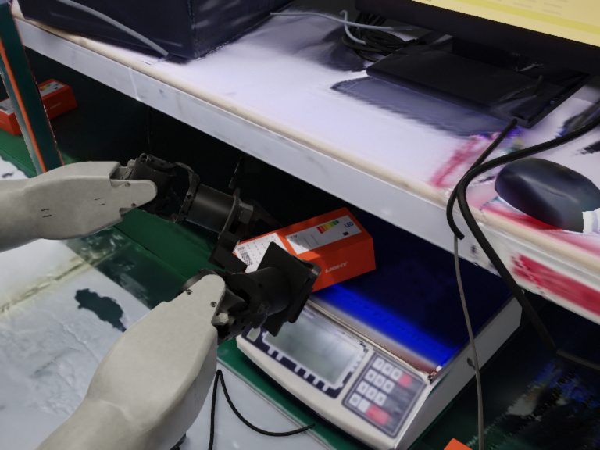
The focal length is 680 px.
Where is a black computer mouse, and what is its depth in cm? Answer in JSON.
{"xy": [562, 208], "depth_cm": 58.5}
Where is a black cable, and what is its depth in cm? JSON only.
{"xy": [504, 133], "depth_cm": 70.1}
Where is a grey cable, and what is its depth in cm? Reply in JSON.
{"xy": [130, 33], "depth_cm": 93.5}
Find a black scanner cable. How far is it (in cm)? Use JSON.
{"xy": [225, 391], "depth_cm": 99.1}
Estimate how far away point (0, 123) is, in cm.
172.6
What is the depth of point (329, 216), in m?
1.007
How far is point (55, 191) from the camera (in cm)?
92.2
